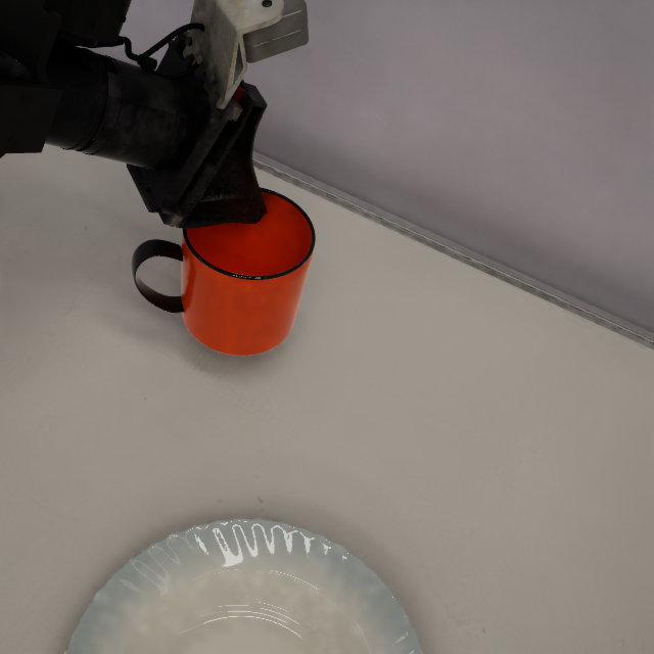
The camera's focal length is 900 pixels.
The straight-line distance between the spot at (26, 367) and the orange mug at (266, 272) is 0.190 metres.
The spot at (205, 341) has a depth from the camera of 0.633 metres.
As the crow flies, the spot at (160, 233) to the spot at (211, 233) is 0.119 metres.
